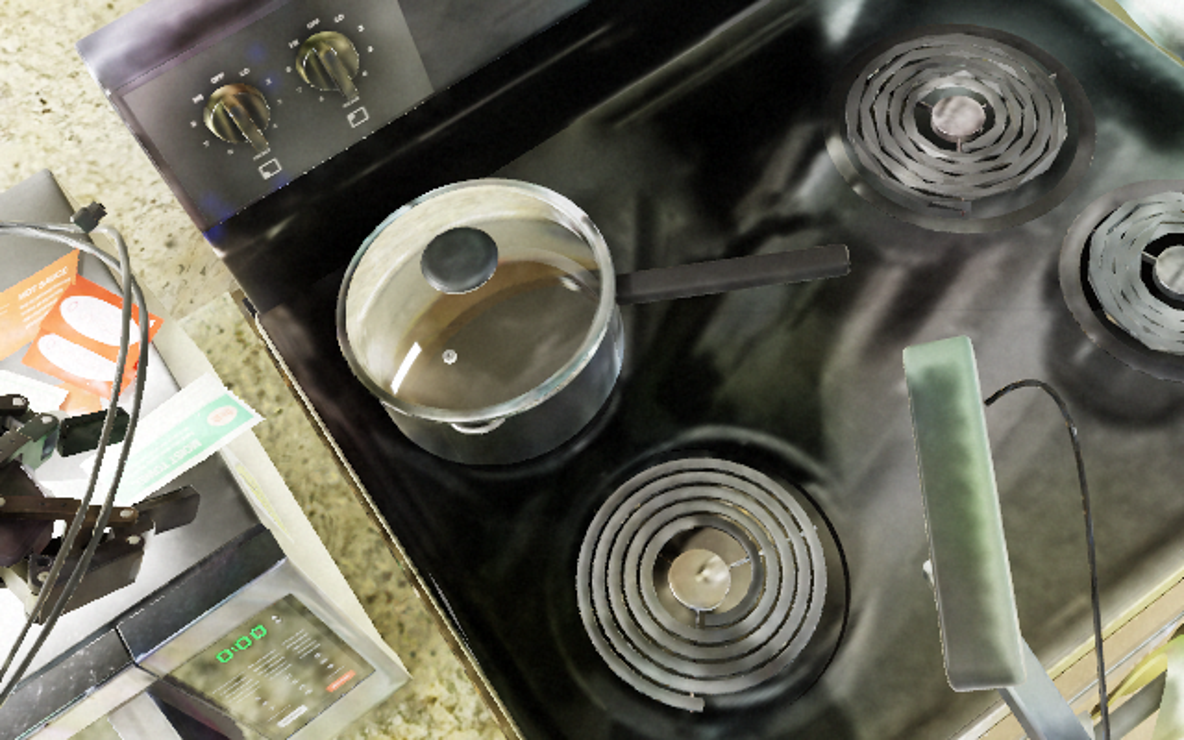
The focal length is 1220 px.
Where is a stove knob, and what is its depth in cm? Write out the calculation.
Location: (234, 119)
Endpoints: (203, 114), (270, 118)
Size in the image = sqrt((270 - 203)^2 + (118 - 114)^2) = 67 px
True size ≈ 4.4 cm
Distance from the camera = focal length * true size / size in the image = 1220 * 4.4 / 67 = 80.1 cm
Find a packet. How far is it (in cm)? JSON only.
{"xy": [43, 293], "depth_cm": 76.1}
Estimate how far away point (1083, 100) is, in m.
1.01
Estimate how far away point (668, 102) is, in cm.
106.9
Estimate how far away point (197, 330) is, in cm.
108.6
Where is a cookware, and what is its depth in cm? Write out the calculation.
Location: (518, 283)
Endpoints: (336, 300), (610, 300)
Size in the image = 610 - 336 = 274 px
True size ≈ 20.1 cm
Distance from the camera = focal length * true size / size in the image = 1220 * 20.1 / 274 = 89.5 cm
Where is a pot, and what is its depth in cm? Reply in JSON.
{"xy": [594, 378], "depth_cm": 87.4}
